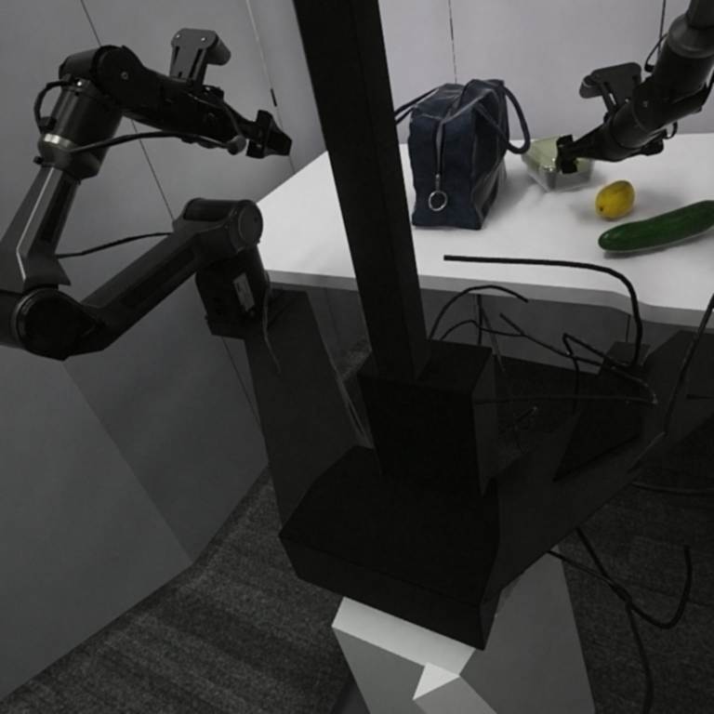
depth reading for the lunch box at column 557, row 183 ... 966 millimeters
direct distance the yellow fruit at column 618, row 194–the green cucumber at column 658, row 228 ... 113 millimeters
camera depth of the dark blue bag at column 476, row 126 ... 881 millimeters
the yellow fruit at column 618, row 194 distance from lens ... 844 millimeters
